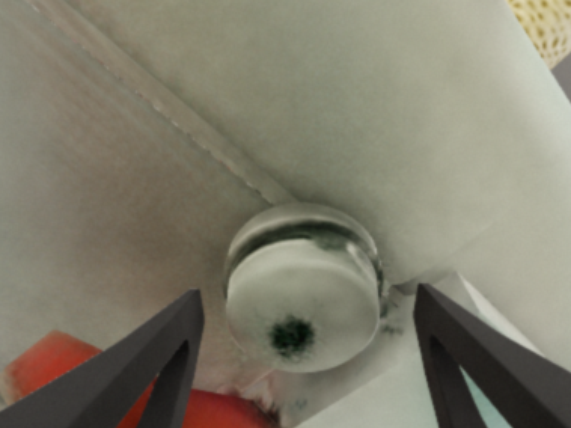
How far does the sewing machine dial at [323, 285] lie from the point of view of this shot?
Options: 2 cm | 4 cm | 6 cm | 10 cm
10 cm
Which is farther from the spot the photo was taken from, the spot at pixel [112, 9] or the spot at pixel [97, 294]?
Options: the spot at pixel [112, 9] | the spot at pixel [97, 294]
the spot at pixel [97, 294]
Can you tell how far the spot at pixel [258, 374] is from the camera?
Options: 47 cm | 17 cm | 10 cm | 28 cm
17 cm
Is it the case that the spot at pixel [61, 234] is closer to the camera than the spot at pixel [151, 360]?
Options: Yes | No
No
Looking at this photo, what's the depth of the spot at pixel [395, 255]?
Options: 13 cm | 58 cm | 125 cm | 27 cm
13 cm
Need depth of the spot at pixel [202, 51] from the camera.
Options: 17 cm | 9 cm | 5 cm | 3 cm
9 cm
